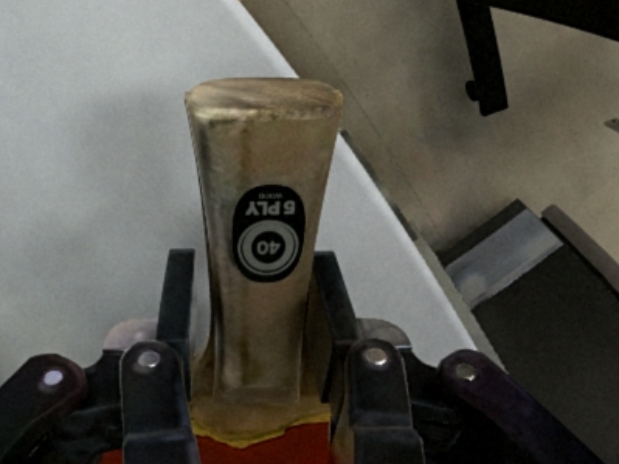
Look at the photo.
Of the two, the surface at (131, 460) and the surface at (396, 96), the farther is the surface at (396, 96).
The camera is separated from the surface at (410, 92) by 107 centimetres.
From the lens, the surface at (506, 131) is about 117 centimetres away.
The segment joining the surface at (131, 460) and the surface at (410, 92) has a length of 110 centimetres.
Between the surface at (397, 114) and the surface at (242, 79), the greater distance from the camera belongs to the surface at (397, 114).
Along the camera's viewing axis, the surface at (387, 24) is 99 centimetres out.
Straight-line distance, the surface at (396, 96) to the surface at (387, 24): 17 centimetres.
